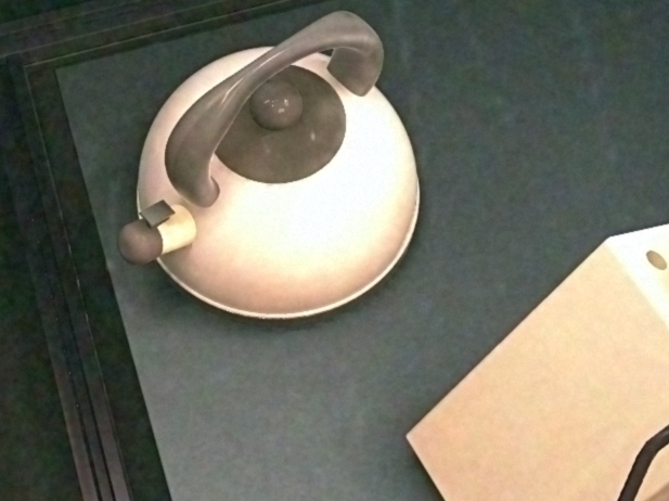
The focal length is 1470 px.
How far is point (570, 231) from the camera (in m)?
0.654
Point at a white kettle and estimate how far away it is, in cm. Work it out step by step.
Position in the image: (189, 201)
Opposite edges: (119, 252), (407, 134)
Span in the image = √((407 − 119)² + (252 − 134)²) = 311 px
Real span ≈ 13.5 cm
Distance from the camera = focal length × real span ÷ span in the image = 1470 × 13.5 ÷ 311 = 63.8 cm
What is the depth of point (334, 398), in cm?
62.8
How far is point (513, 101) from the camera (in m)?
0.689
